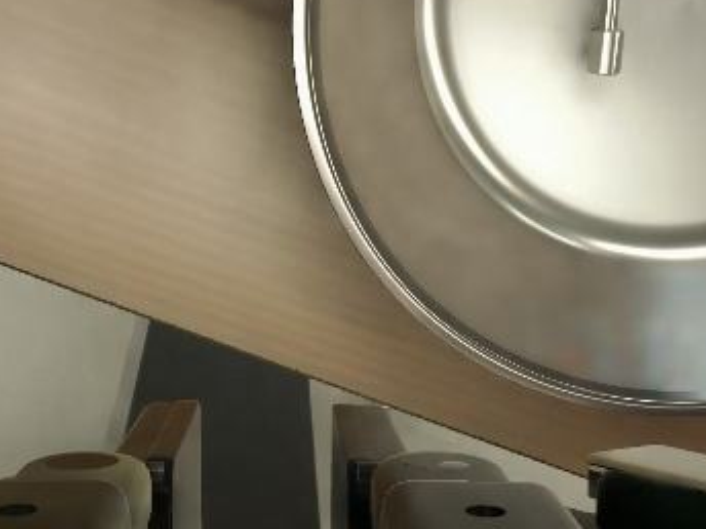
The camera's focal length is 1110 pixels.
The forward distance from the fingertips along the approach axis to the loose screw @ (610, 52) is 4.5cm.
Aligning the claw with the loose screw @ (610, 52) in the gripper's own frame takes 5.7cm right and 6.3cm up.
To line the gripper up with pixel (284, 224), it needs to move 0.3cm right.
